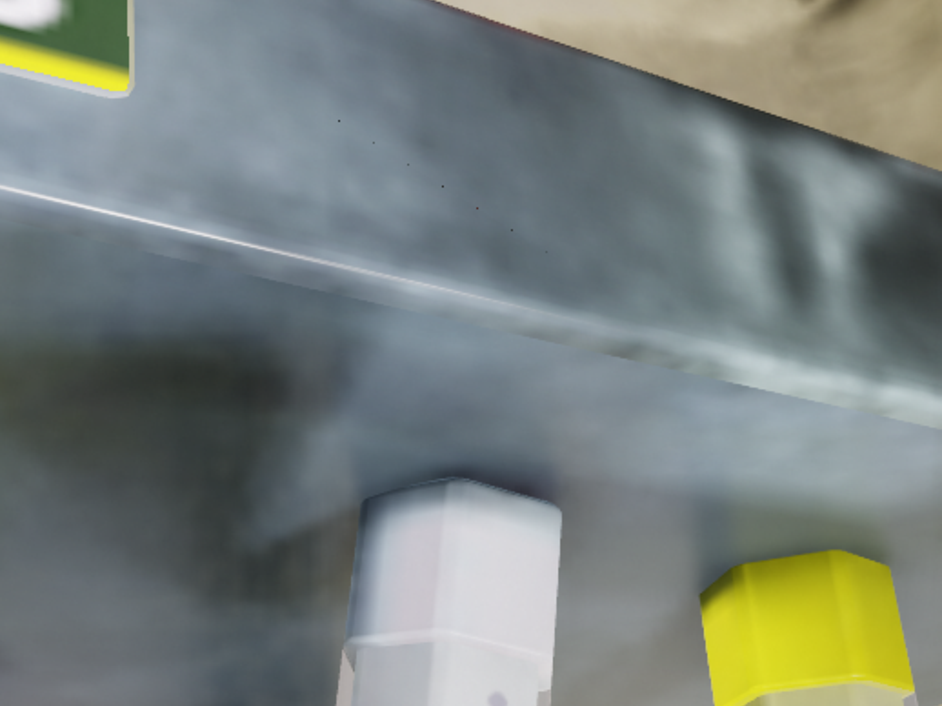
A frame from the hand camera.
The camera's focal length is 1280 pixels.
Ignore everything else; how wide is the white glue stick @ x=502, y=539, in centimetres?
2.0 cm
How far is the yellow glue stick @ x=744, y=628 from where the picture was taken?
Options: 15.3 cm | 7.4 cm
15.3 cm
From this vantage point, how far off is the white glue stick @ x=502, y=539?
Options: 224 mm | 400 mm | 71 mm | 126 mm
126 mm
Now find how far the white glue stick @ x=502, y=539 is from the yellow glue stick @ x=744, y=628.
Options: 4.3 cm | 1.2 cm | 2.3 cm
4.3 cm
